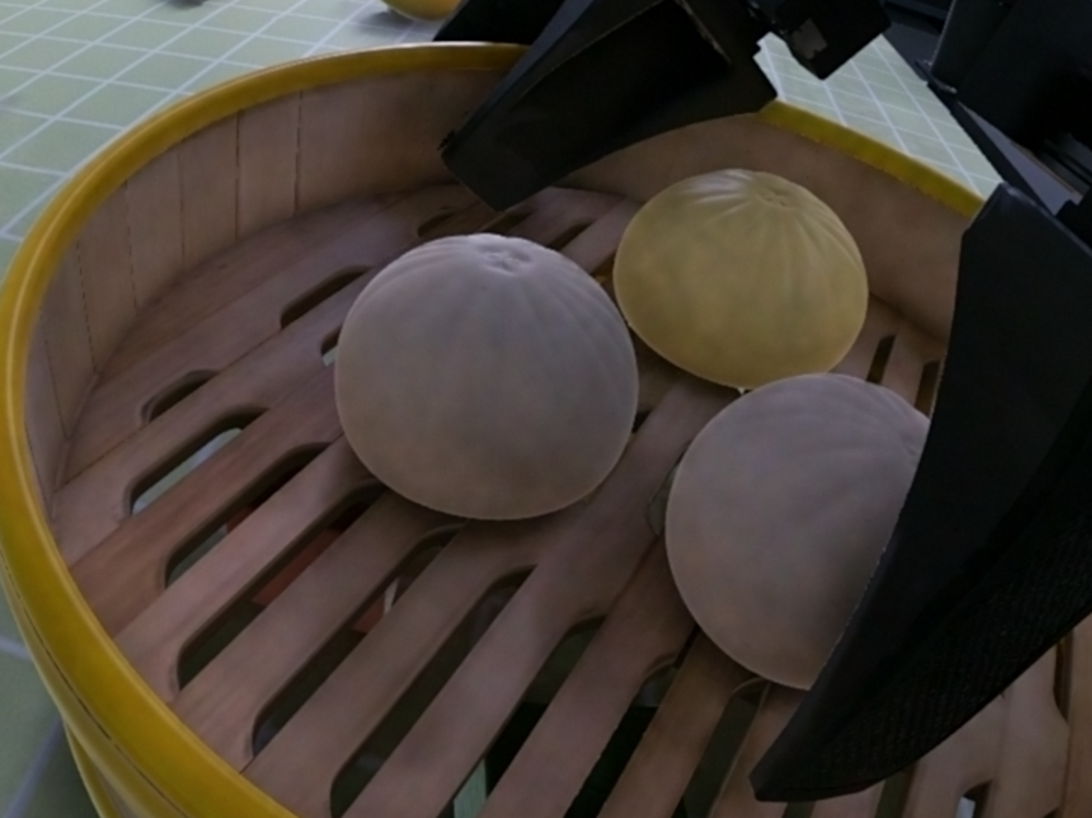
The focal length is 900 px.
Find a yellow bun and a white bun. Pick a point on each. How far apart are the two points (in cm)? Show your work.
Yellow bun: at (731, 287), depth ≈ 16.8 cm
White bun: at (506, 326), depth ≈ 13.1 cm
Gap in the image plane ≈ 4.2 cm
Depth gap = 16.8 − 13.1 = 3.7 cm
Straight-line distance = √(gap in the image plane² + depth gap²) = √(4.2² + 3.7²) = 5.6 cm
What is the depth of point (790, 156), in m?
0.232
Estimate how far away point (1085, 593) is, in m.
0.085
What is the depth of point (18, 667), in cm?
15.8
